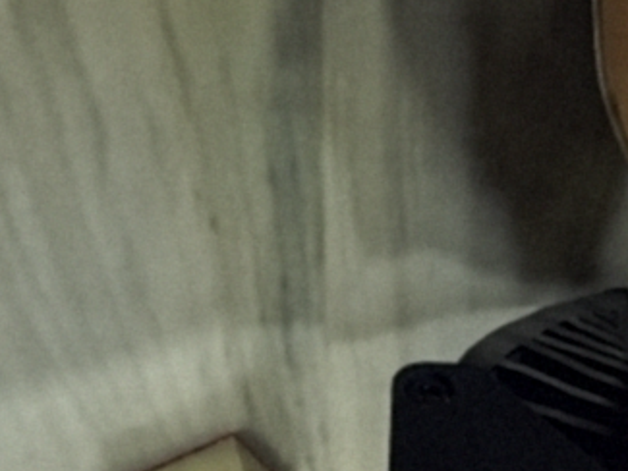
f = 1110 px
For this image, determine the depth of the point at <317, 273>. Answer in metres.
0.178 m
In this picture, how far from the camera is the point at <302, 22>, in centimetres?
13.9 cm
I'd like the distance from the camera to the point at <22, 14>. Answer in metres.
0.128 m
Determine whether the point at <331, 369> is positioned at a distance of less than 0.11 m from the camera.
No
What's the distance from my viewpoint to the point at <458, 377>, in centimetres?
14.8 cm
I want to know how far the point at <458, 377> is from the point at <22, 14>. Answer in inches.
2.8 in
